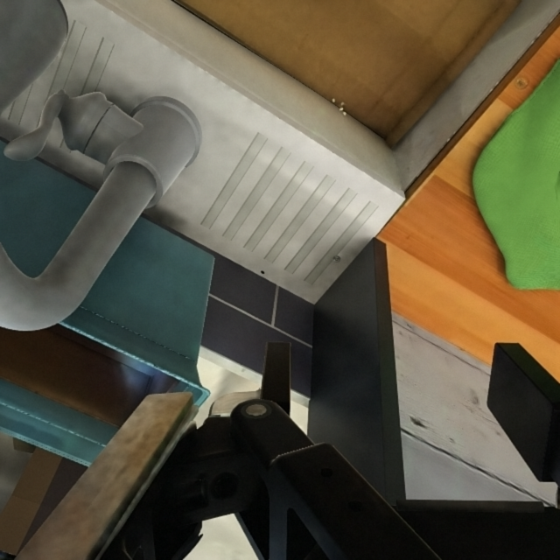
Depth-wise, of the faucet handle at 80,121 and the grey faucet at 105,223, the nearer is the grey faucet.
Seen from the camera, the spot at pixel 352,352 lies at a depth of 34 centimetres.
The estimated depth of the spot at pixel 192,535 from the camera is 11 centimetres.
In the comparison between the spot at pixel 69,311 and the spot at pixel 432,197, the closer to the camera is the spot at pixel 69,311.
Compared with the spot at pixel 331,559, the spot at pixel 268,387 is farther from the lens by 5 centimetres.
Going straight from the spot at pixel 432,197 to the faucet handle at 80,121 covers 23 centimetres.
